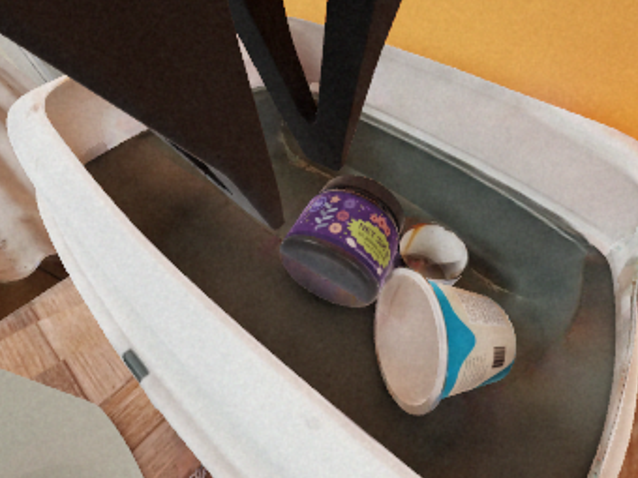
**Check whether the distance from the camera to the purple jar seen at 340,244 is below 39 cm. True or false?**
true

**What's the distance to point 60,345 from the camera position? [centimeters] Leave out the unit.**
28.5

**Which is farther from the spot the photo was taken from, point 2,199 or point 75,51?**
point 2,199

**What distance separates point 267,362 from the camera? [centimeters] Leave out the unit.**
9.0

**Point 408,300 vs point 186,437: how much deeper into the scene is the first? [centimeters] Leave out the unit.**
11.8

